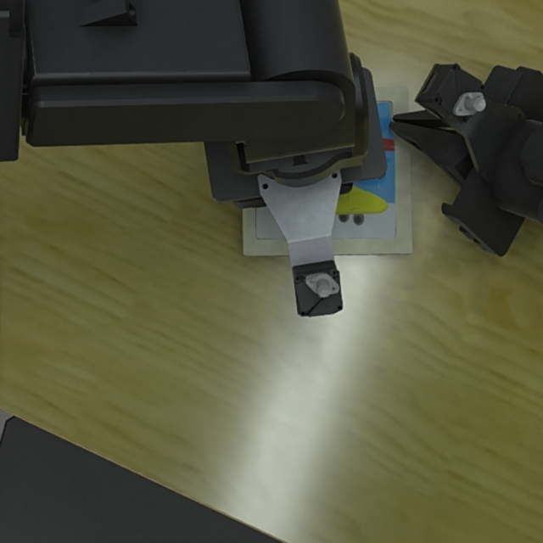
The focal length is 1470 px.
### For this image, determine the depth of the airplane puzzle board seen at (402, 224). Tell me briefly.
The airplane puzzle board seen at (402, 224) sits about 37.6 inches away.

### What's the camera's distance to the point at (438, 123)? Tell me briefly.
I'd estimate 35.9 inches.

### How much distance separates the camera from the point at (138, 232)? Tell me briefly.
The camera is 37.7 inches from the point at (138, 232).

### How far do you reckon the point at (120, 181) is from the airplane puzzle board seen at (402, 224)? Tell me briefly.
Close to 7.3 inches.

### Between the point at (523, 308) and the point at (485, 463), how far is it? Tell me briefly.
The distance is about 4.1 inches.

